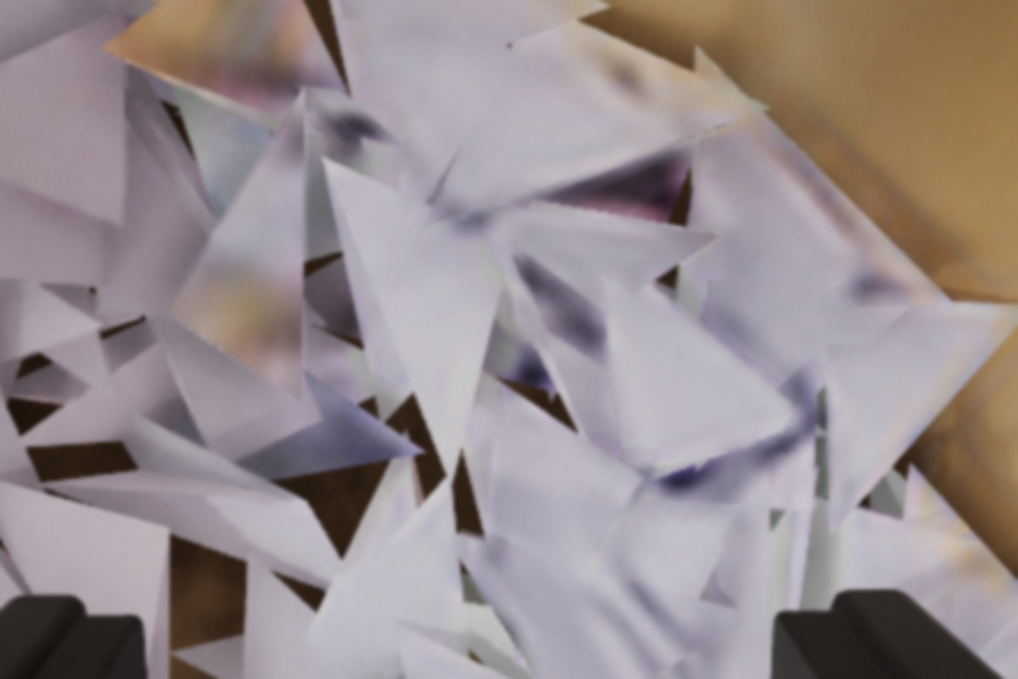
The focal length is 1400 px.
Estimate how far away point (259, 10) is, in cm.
10.9
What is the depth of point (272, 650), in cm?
12.9
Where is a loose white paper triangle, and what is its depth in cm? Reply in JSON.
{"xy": [894, 383], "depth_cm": 12.5}
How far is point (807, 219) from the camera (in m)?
0.122
